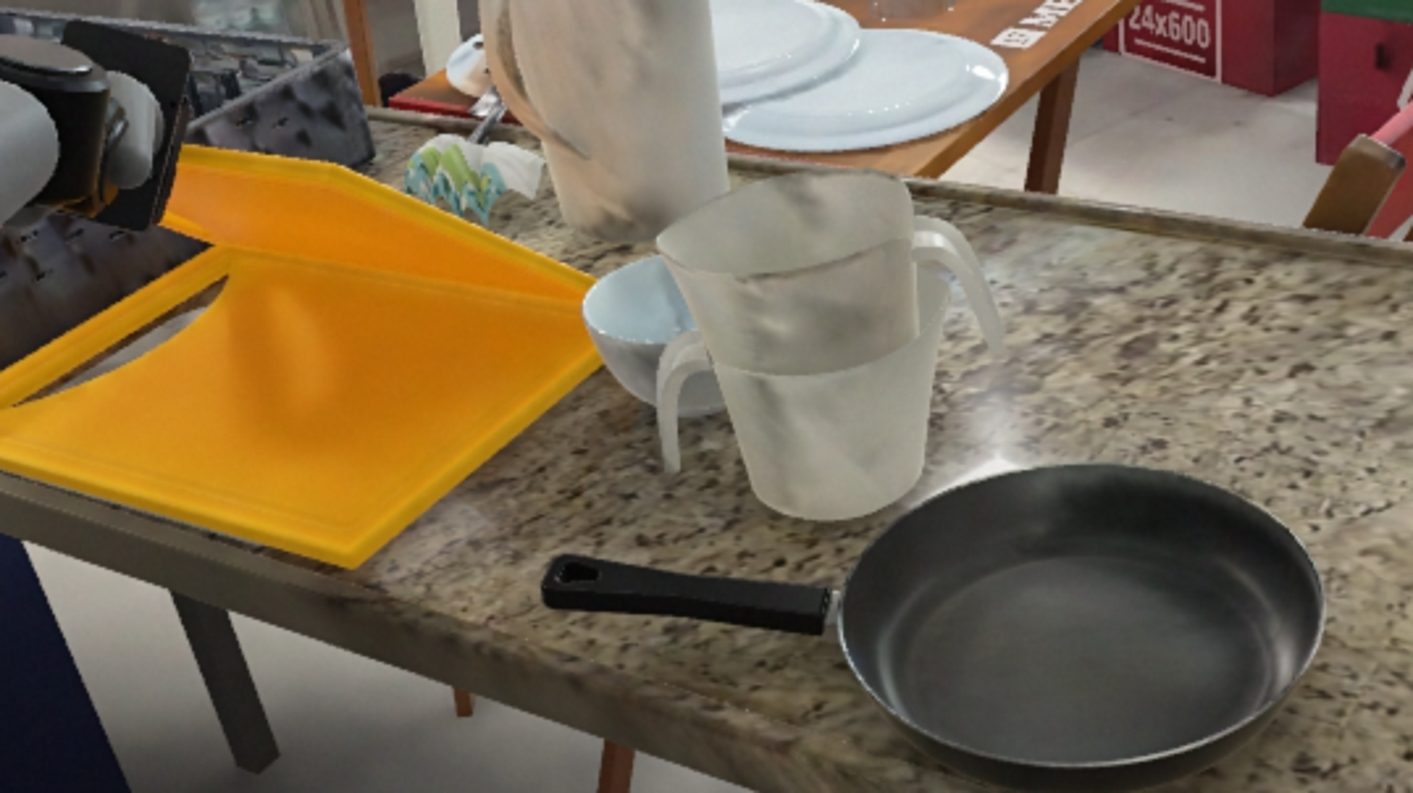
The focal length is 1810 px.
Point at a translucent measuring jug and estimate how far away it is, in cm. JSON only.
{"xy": [749, 303], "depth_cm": 92.4}
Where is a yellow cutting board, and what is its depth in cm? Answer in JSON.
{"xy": [290, 200], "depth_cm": 104.9}
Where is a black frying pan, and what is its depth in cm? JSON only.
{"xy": [973, 615], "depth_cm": 91.9}
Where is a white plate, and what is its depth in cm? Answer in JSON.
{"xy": [889, 101], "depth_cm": 148.6}
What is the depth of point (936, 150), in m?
1.435
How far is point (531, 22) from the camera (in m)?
1.258
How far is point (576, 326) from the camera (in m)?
1.205
